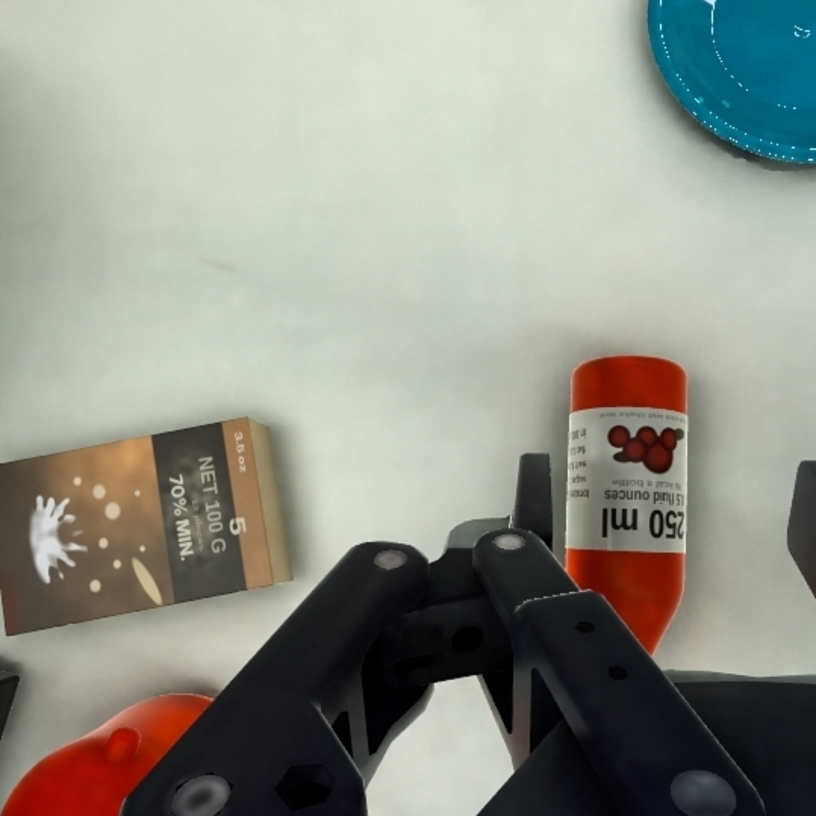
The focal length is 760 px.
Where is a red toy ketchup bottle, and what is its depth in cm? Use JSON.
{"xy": [645, 577], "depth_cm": 19.7}
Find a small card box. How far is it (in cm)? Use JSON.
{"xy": [127, 523], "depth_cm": 21.1}
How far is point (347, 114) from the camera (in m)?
0.244
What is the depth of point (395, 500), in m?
0.232
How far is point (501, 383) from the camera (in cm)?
23.5
